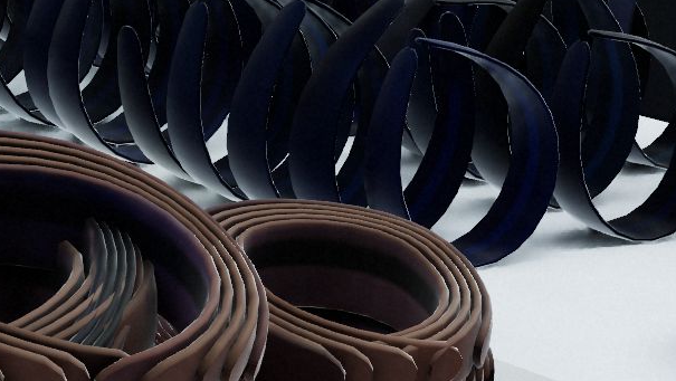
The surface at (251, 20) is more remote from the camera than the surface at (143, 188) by 784 mm.
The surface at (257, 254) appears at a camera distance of 924 mm.
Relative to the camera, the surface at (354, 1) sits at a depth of 1574 mm.
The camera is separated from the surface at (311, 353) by 822 mm.
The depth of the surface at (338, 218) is 946 mm.
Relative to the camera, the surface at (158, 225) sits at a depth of 751 mm.
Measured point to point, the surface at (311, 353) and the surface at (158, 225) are 101 mm apart.
